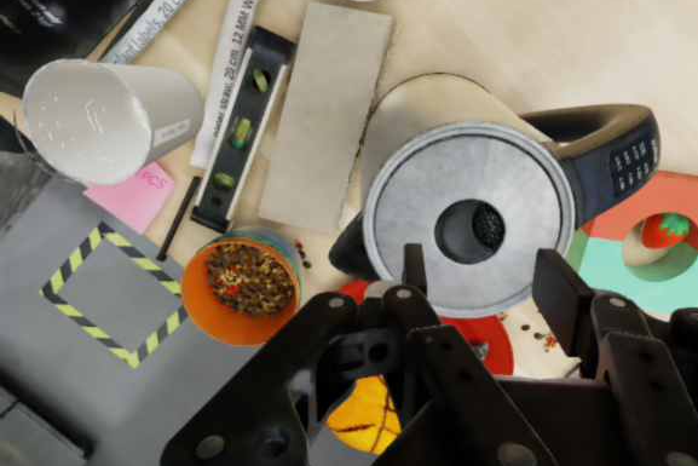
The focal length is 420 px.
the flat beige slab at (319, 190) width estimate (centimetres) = 8.6
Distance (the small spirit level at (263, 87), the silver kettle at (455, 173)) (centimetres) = 26.6
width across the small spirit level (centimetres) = 4.4
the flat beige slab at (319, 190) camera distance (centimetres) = 44.4
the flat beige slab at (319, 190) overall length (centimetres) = 22.8
